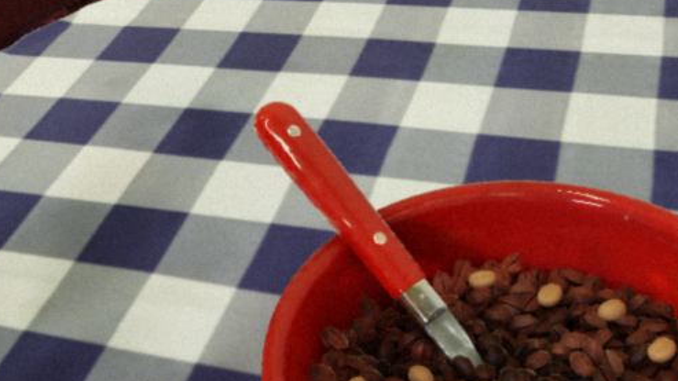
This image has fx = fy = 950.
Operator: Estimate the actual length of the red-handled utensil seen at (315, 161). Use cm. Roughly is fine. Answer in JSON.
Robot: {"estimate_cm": 11}
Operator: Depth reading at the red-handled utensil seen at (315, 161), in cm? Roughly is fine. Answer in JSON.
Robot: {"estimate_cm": 34}
